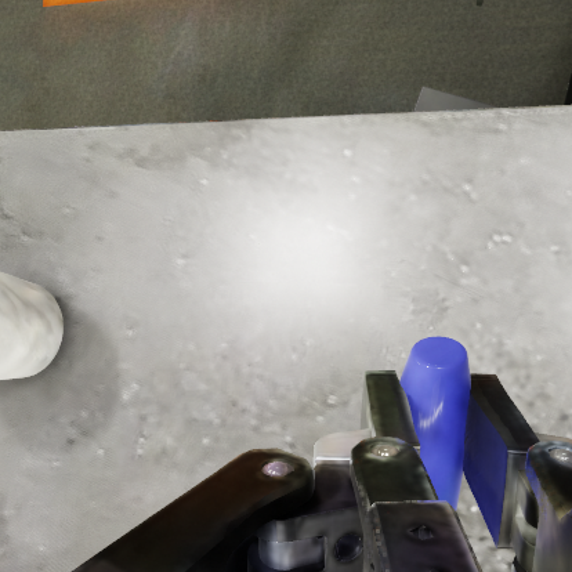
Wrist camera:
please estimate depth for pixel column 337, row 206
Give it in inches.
17.7 inches

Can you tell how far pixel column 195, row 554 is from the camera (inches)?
3.8 inches

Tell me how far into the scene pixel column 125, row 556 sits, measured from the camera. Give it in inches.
3.8 inches

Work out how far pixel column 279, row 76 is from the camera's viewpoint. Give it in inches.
60.8 inches

